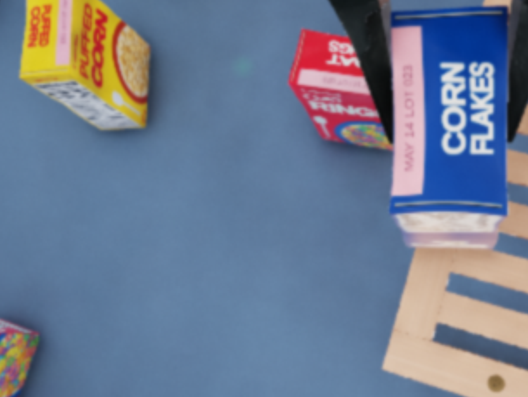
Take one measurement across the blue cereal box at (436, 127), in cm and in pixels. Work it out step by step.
True size: about 3.7 cm
Opposite edges: (392, 127), (506, 127)
Apparent size = 506 - 392 = 114 px
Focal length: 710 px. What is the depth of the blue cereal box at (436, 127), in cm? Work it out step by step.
Distance from the camera = focal length * true size / apparent size = 710 * 3.7 / 114 = 23.0 cm
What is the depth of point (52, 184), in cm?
62.1
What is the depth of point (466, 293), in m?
0.522
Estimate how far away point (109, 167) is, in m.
0.611
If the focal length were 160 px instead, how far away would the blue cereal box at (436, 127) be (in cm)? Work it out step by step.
Distance from the camera = focal length * true size / apparent size = 160 * 3.7 / 114 = 5.2 cm
